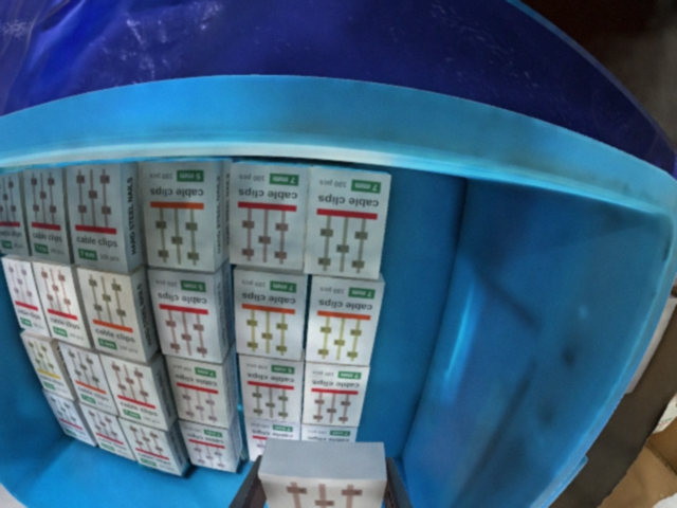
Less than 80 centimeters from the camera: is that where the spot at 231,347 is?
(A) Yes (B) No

(A)

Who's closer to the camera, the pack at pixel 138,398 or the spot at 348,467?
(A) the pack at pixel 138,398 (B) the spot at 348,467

(B)

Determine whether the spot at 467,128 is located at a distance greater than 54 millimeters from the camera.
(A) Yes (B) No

(A)

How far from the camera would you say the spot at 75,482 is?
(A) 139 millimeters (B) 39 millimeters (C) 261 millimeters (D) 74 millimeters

(C)

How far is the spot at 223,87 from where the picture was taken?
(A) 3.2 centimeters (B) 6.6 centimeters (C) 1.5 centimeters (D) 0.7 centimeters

(B)

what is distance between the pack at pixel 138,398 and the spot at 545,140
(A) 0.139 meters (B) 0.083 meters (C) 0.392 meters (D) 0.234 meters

(C)

